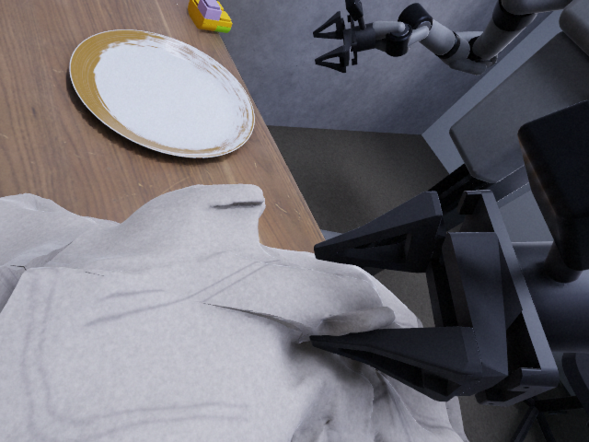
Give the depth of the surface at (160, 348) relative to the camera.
5.5 inches.
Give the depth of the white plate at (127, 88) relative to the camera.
18.3 inches.
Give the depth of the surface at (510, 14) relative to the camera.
28.2 inches.
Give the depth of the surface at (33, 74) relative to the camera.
15.9 inches.
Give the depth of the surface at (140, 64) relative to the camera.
19.8 inches.
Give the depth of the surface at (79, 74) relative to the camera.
16.6 inches.
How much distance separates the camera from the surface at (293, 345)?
7.5 inches.
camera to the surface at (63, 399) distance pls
4.6 inches.
